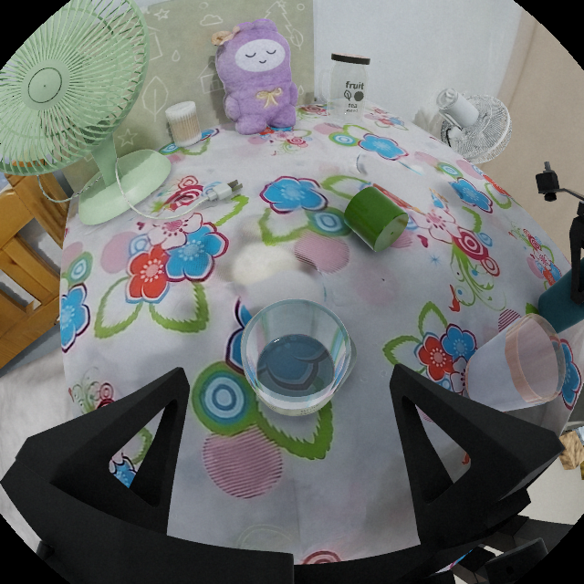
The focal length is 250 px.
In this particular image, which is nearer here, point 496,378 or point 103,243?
point 496,378

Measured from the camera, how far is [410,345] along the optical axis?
0.20 meters

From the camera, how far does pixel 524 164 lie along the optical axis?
0.75 meters

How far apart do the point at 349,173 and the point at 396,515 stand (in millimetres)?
394

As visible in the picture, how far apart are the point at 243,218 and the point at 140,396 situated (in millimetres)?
241

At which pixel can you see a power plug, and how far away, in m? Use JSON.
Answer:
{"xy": [220, 192], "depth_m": 0.286}

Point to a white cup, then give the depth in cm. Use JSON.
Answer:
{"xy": [525, 366], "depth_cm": 15.4}

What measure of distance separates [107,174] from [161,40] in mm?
266

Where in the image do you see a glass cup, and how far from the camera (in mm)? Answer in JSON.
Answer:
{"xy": [304, 341], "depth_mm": 196}

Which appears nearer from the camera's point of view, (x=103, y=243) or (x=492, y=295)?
(x=492, y=295)

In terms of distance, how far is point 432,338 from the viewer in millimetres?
203

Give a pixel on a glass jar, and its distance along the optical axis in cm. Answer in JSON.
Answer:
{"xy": [342, 109], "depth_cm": 39.1}

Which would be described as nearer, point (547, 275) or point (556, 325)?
point (556, 325)

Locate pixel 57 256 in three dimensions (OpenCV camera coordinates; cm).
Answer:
(-57.6, -8.6, 42.5)

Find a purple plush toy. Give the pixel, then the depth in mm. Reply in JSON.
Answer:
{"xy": [247, 98], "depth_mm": 338}

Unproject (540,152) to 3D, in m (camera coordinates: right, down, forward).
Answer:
(1.175, -0.657, 0.637)

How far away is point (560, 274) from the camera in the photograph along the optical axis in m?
0.24

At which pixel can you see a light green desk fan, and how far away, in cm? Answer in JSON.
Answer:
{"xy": [90, 92], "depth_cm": 13.4}

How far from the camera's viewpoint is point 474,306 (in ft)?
0.72

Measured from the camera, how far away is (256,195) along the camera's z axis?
30.0 centimetres

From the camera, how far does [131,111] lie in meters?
0.31

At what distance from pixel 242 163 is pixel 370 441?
14.95 inches

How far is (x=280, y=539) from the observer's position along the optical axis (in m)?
0.12
